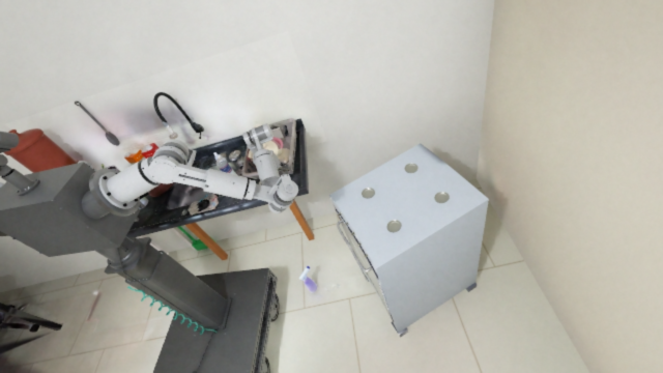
Along the viewing direction, how far away is the dirty cloth at (211, 198)? 1.68 m
From where this photo was taken, how far away is the surface at (438, 52)? 1.65 m
Compute the depth of the black tap at (170, 97) in camera coordinates. 1.64 m
For this image, determine the depth of the surface at (53, 111). 1.71 m
Estimate how far from the lens the surface at (518, 232) is. 1.87 m
Judging from the image, how far is the surface at (53, 111) from the black tap at (170, 97)? 0.69 m
How far away does the surface at (146, 264) sit from the point where this was shot? 1.27 m
Give me the direct distance from the dirty cloth at (211, 198) to the surface at (146, 264). 0.50 m
